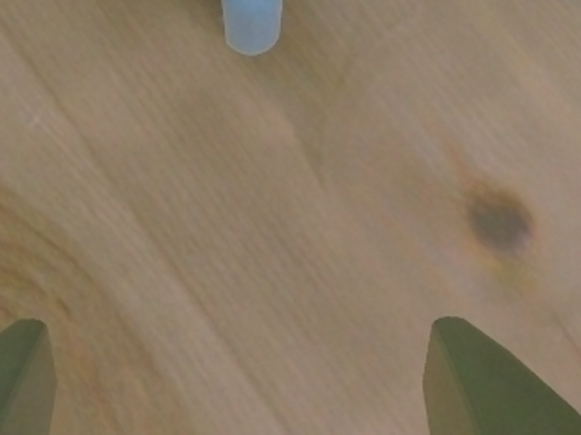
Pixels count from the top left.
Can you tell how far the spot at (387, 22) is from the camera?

Around 8.2 inches.

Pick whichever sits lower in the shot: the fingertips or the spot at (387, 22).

The fingertips.

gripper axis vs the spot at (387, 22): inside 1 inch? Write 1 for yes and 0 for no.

0

